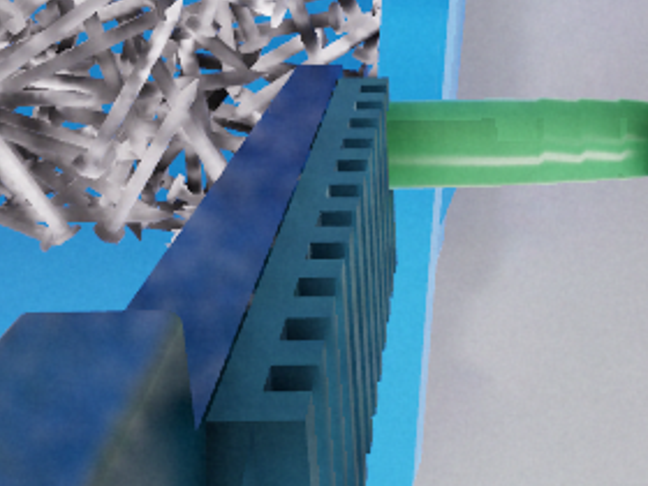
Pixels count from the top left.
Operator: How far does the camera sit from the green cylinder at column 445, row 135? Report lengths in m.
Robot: 0.082 m from the camera.
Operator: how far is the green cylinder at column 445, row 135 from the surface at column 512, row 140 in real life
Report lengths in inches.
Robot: That's roughly 0.2 in.
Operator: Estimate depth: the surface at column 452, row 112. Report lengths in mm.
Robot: I'd estimate 83 mm.
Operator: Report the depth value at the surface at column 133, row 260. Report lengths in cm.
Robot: Roughly 17.4 cm from the viewpoint.
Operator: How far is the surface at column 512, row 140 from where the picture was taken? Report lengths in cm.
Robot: The camera is 8.1 cm from the surface at column 512, row 140.
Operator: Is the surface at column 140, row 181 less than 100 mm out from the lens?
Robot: No.
